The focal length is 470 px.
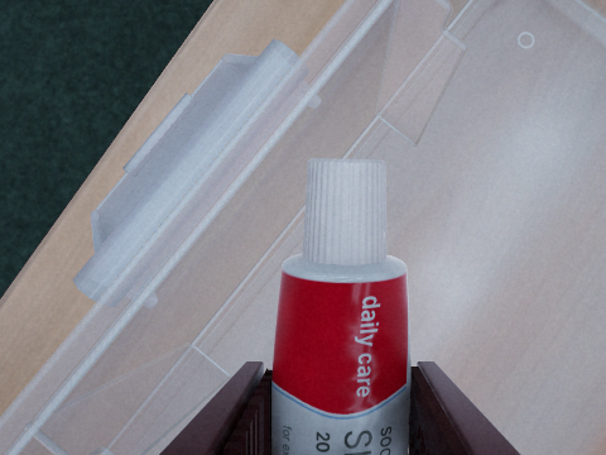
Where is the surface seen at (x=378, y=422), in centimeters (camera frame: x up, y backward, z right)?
(-3.7, -8.8, 1.4)

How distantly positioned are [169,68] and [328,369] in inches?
6.41

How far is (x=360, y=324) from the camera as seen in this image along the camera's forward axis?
0.082m

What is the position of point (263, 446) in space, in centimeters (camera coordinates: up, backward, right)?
(-3.9, -8.4, -0.7)

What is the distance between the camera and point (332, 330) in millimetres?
82

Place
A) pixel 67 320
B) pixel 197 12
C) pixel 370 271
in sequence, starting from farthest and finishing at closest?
1. pixel 197 12
2. pixel 67 320
3. pixel 370 271

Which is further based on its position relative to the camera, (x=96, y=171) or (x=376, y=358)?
(x=96, y=171)

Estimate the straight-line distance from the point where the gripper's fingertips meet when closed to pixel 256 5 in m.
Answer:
0.171

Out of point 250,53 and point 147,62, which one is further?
point 147,62

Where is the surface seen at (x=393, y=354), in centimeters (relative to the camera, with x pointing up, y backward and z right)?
(-2.4, -8.6, 1.7)

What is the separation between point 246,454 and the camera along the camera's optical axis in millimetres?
70

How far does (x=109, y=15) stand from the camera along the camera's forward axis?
2.836 feet

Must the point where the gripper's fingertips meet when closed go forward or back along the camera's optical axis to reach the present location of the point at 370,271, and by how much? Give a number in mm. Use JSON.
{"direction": "back", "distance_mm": 21}

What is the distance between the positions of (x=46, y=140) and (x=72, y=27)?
0.680 feet

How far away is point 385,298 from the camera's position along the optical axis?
0.081m

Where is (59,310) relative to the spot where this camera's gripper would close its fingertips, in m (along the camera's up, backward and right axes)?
(0.006, -0.101, -0.107)

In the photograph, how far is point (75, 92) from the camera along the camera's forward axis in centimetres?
86.0

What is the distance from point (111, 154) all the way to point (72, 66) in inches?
30.57

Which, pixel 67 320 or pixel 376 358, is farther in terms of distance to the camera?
pixel 67 320

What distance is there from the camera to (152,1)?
0.859 meters

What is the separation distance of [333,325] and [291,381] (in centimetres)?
1.5

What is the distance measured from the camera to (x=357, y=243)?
8.1cm

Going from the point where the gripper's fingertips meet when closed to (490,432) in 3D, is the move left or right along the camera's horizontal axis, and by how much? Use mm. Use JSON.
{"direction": "right", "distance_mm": 18}

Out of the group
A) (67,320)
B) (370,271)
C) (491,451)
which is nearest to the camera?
(491,451)

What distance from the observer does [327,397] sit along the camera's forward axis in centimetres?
8.6
